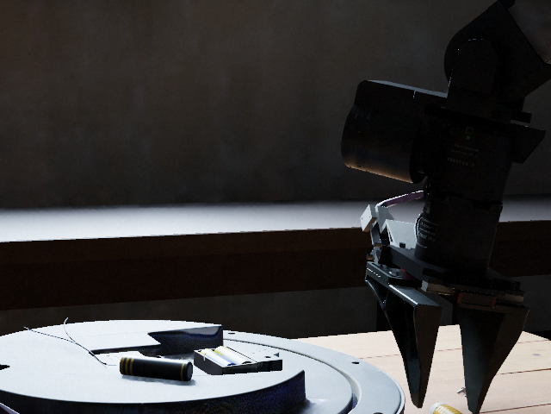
For pixel (287, 240) versus pixel (409, 361), closer to the camera is pixel (409, 361).
Straight-line distance, pixel (178, 109) to pixel (287, 240): 35 cm.
The straight-line distance between pixel (285, 106) and pixel (437, 316) is 88 cm.
The estimated depth of pixel (178, 109) from the camera is 159 cm.
The 3D distance between pixel (18, 254) and pixel (536, 117) comes to 99 cm.
Pixel (536, 117) lies at roughly 187 cm from the camera.
